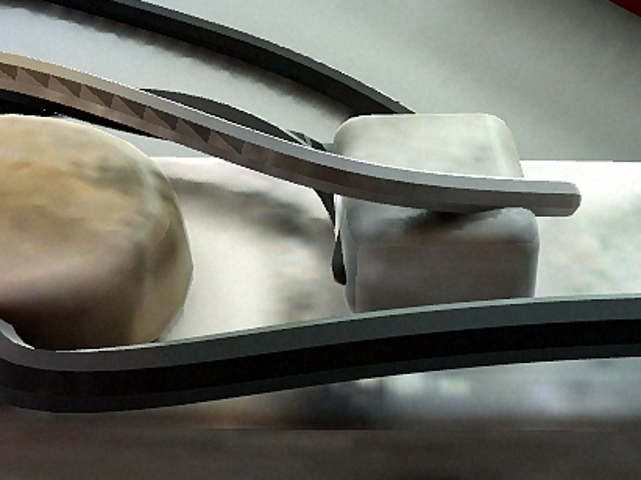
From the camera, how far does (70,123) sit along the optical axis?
0.25 metres

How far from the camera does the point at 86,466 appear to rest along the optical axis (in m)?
0.23

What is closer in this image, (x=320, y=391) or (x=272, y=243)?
(x=320, y=391)

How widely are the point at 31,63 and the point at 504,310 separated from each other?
2.50 inches

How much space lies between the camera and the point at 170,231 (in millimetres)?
238

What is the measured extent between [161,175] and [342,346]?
50 millimetres

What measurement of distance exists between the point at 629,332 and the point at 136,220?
0.06 metres

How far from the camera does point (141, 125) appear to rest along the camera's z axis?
0.760 ft

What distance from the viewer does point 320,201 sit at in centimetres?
26.2

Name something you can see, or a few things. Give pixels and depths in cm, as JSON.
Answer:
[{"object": "cable", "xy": [520, 195], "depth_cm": 23.6}]

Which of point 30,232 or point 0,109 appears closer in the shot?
point 30,232

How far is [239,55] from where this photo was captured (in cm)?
34.8

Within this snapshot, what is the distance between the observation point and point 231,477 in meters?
0.23

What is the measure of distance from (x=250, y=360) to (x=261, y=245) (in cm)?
5.1

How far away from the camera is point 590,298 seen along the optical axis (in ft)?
0.69

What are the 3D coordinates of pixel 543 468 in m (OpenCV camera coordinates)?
(0.024, 0.025, 0.233)

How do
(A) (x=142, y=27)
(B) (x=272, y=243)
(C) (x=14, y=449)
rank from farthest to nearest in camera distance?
1. (A) (x=142, y=27)
2. (B) (x=272, y=243)
3. (C) (x=14, y=449)

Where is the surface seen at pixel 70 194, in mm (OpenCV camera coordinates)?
(-28, -5, 240)
